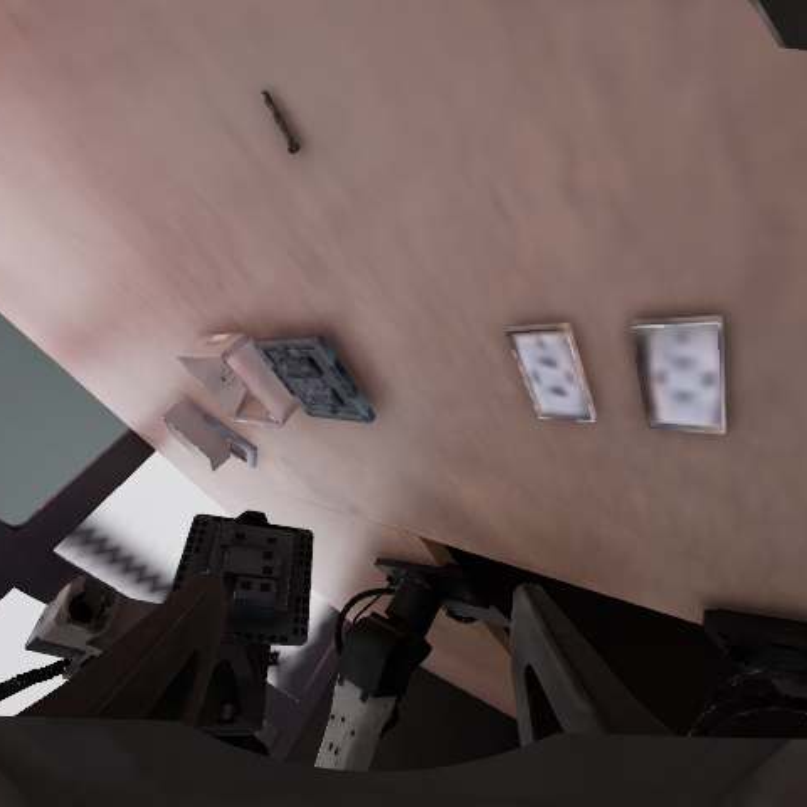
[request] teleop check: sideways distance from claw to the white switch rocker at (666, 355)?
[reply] The side-to-side move that centers the gripper on the white switch rocker at (666, 355) is 0.121 m right.
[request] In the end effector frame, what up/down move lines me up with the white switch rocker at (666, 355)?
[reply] Relative to where the jaws point in the wrist view, the white switch rocker at (666, 355) is 0.013 m up.
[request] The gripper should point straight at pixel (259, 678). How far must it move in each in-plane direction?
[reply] To aim the arm at pixel (259, 678), jog it 0.083 m left and 0.195 m down.
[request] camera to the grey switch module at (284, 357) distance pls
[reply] Measured from the camera, the grey switch module at (284, 357) is 0.347 m away.
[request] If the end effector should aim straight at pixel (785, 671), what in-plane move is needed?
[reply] Lining up the fingers on pixel (785, 671) means moving them 0.248 m right and 0.197 m down.
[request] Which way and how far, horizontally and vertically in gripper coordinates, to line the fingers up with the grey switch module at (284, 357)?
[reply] The in-plane displacement from the gripper axis to the grey switch module at (284, 357) amounts to 0.086 m left and 0.047 m down.
